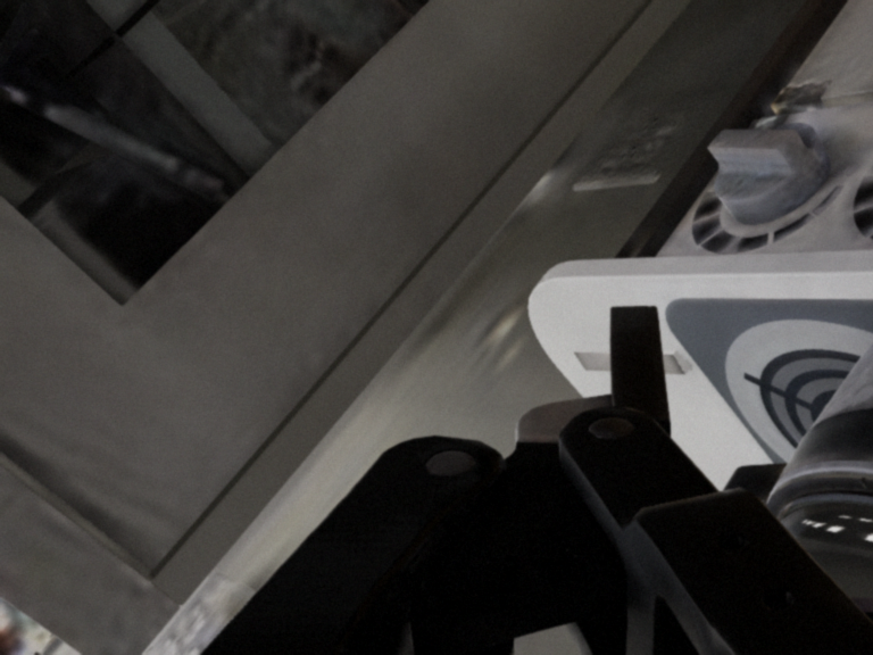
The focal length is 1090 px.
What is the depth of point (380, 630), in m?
0.09
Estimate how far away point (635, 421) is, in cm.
12.2
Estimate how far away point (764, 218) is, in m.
0.37
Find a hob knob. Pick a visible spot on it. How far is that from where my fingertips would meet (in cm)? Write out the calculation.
Where the fingertips would meet: pixel (812, 360), depth ~ 16.9 cm
Hob knob: pixel (751, 176), depth ~ 37.0 cm
Ahead = object depth - fingertip depth = 37.0 - 16.9 = 20.1 cm
Right of the fingertips ~ 2.2 cm
Down from the fingertips ~ -5.6 cm
Total distance = sqrt(ahead**2 + right**2 + down**2) = sqrt(20.1**2 + 2.2**2 + (-5.6)**2) = 21.0 cm
